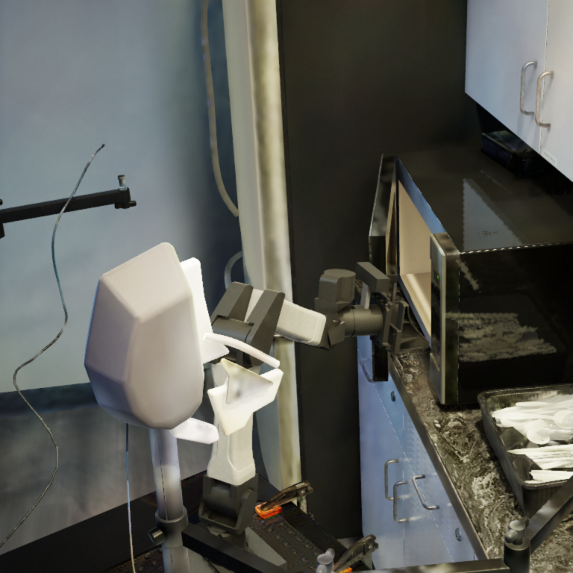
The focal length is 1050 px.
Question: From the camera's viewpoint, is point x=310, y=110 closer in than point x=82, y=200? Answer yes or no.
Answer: No.

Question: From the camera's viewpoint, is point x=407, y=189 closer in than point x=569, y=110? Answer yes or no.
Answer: No.

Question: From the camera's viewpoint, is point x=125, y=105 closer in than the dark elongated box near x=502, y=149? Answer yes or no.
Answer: No.

